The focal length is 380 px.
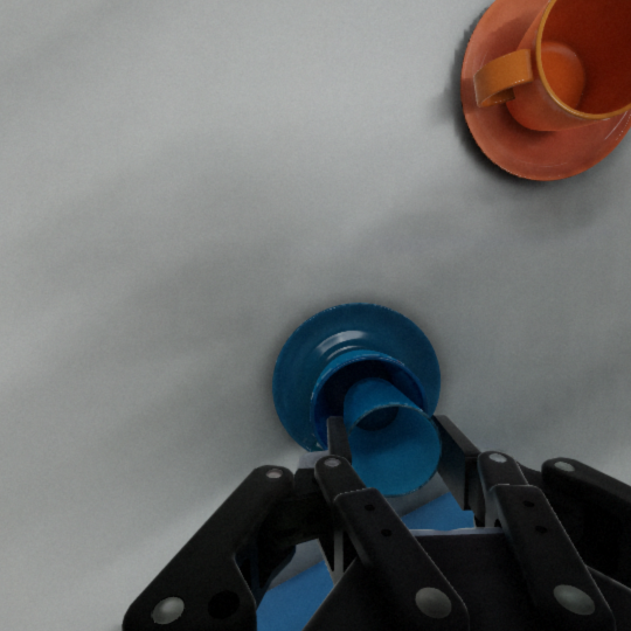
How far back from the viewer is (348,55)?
0.200m

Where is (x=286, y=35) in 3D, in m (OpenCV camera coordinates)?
(-0.014, -0.143, 0.198)

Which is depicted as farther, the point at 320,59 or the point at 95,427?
the point at 95,427

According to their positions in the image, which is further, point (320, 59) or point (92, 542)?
point (92, 542)

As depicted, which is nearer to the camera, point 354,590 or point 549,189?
point 354,590

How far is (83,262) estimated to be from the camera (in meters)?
0.211

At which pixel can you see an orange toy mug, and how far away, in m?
[616, 47], 0.181 m

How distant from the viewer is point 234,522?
90mm

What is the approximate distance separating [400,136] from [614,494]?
184 mm

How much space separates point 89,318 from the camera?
8.49 inches

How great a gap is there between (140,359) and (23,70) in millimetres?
158

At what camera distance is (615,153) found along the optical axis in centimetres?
21.1

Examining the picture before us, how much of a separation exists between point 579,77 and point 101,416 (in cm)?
32.4

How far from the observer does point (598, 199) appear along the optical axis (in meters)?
0.215

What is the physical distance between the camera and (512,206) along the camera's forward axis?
21.4 centimetres

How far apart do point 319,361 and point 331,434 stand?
0.078 metres

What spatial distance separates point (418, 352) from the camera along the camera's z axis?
8.61 inches

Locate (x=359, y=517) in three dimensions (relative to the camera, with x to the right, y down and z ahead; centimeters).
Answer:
(1.0, 4.7, 8.5)
